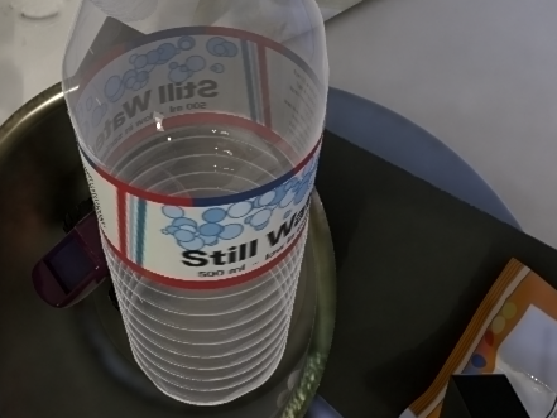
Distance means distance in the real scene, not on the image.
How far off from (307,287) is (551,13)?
0.327m

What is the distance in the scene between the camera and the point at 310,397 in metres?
0.177

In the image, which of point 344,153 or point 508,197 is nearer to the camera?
point 344,153

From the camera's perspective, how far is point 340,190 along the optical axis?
10.23 inches

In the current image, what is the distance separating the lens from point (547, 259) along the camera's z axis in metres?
0.241

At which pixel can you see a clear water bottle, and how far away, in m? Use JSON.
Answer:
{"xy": [183, 48], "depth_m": 0.097}

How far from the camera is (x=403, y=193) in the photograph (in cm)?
25.4

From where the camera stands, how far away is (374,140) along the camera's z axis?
0.313 m

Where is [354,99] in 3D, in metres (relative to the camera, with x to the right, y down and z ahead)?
(0.043, -0.066, 0.327)

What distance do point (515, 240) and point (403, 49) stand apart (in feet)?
0.855

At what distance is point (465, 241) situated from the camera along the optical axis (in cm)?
24.8

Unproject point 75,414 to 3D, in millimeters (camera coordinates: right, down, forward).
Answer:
(-85, 84, 234)

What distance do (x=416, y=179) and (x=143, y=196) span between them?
16.1 centimetres

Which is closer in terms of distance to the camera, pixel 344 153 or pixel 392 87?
pixel 344 153

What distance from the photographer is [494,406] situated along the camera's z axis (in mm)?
71

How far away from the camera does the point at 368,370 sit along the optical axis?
0.254 metres

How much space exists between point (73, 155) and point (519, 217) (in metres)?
0.333
